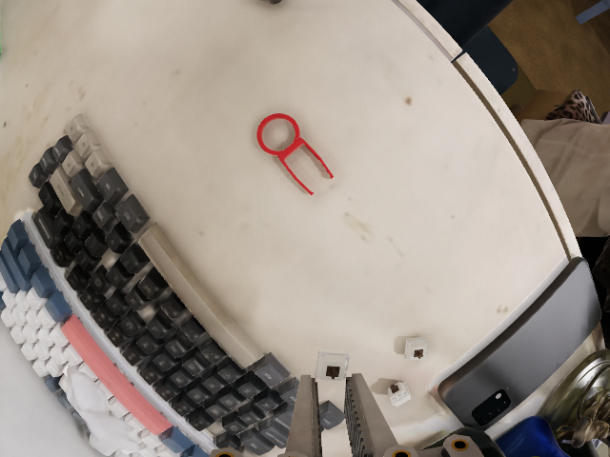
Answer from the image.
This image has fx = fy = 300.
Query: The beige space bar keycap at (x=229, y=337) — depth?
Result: 7.4 in
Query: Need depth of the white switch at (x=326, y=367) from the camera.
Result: 5.2 in
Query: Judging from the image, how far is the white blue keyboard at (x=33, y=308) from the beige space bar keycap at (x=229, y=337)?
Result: 6.9 in
